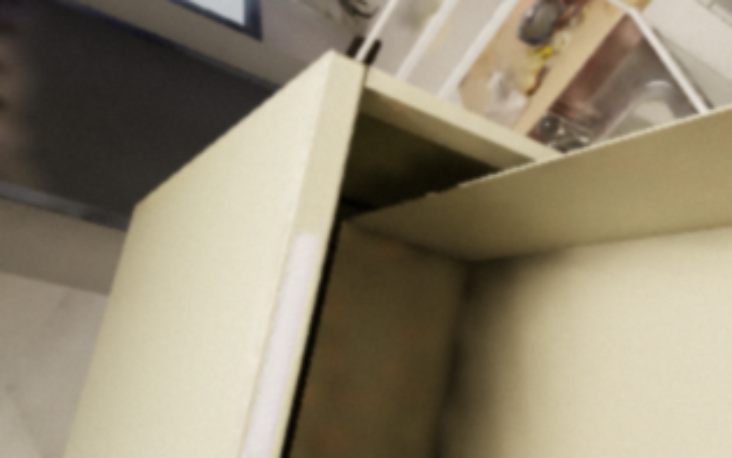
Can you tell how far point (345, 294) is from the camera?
Close to 761 mm.
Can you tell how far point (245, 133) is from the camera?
Close to 599 mm.
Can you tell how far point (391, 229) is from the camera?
Close to 759 mm.
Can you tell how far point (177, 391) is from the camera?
Close to 554 mm.
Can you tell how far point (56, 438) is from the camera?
Close to 1104 mm.
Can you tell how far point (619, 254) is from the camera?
Close to 613 mm.
